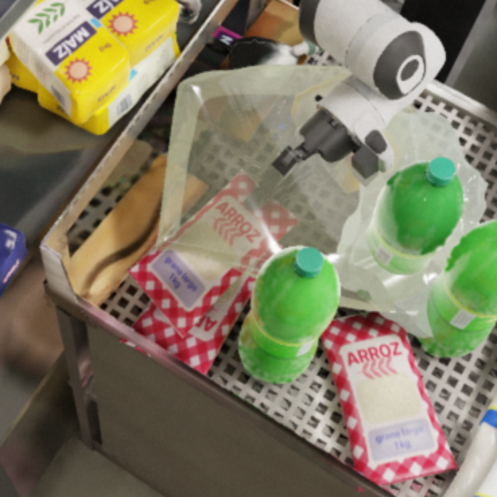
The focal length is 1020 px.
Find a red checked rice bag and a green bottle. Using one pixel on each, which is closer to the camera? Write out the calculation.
Red checked rice bag: pixel (399, 416), depth ≈ 134.9 cm
Green bottle: pixel (292, 311), depth ≈ 115.5 cm
Compare the depths: 115.5 < 134.9
Closer to the camera: green bottle
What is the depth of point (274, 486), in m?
1.592
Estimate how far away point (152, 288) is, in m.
1.386
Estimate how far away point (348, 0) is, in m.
1.325
